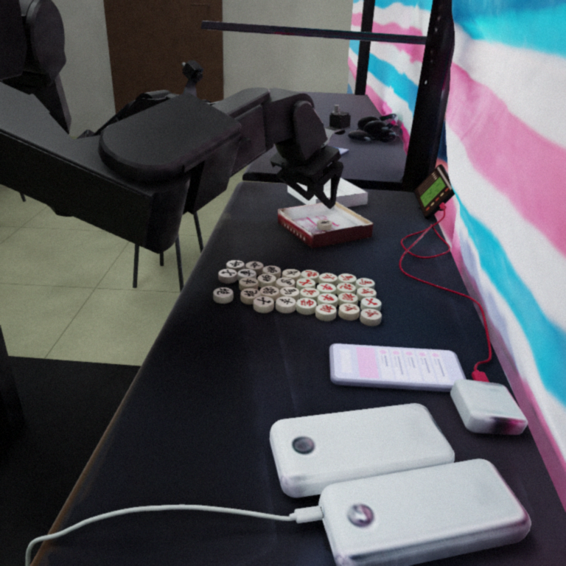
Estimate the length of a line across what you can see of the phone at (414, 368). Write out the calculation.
Real size ≈ 14.4 cm
Endpoints: (329, 363), (463, 372)
Size in pixels = √((463 − 329)² + (372 − 363)²) = 134 px
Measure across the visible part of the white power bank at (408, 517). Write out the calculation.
Real size ≈ 15.0 cm
Endpoints: (326, 532), (517, 499)
Size in pixels = √((517 − 326)² + (532 − 499)²) = 194 px
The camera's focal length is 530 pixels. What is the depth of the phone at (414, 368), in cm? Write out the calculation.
Distance = focal length × real size ÷ size in pixels = 530 × 14.4 ÷ 134 = 57.0 cm
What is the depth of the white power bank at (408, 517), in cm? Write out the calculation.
Distance = focal length × real size ÷ size in pixels = 530 × 15.0 ÷ 194 = 41.0 cm
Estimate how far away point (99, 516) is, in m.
0.376
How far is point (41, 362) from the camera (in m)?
1.347
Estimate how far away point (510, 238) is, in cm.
49.2
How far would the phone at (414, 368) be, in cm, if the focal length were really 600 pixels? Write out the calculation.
Distance = focal length × real size ÷ size in pixels = 600 × 14.4 ÷ 134 = 64.5 cm
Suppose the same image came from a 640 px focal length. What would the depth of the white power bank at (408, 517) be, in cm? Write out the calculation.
Distance = focal length × real size ÷ size in pixels = 640 × 15.0 ÷ 194 = 49.5 cm
